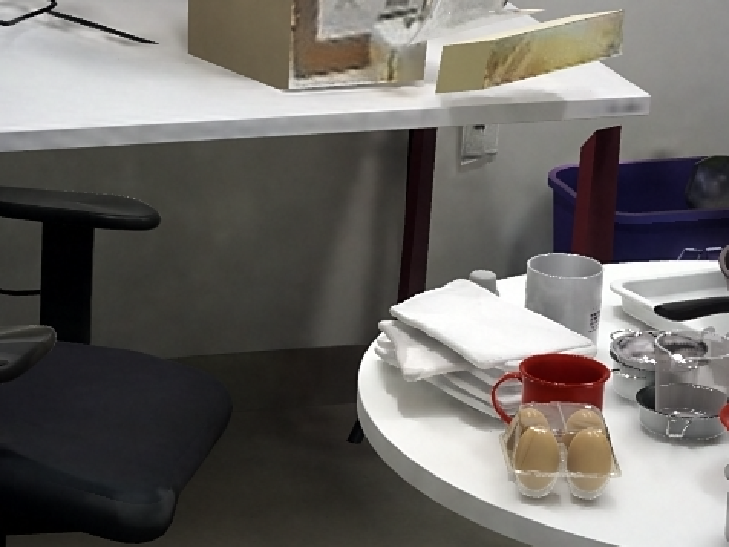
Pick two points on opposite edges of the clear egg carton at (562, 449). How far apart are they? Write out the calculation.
True size ≈ 11.3 cm
Endpoints: (502, 448), (614, 451)
Size in pixels = √((614 - 502)² + (451 - 448)²) = 112 px
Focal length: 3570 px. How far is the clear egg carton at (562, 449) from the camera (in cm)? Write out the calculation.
Depth = focal length × true size / size in pixels = 3570 × 11.3 / 112 = 360.2 cm
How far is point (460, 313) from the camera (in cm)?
368.9
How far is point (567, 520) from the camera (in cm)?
338.4
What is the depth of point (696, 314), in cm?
370.9
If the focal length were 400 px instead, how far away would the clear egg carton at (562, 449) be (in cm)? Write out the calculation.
Depth = focal length × true size / size in pixels = 400 × 11.3 / 112 = 40.4 cm
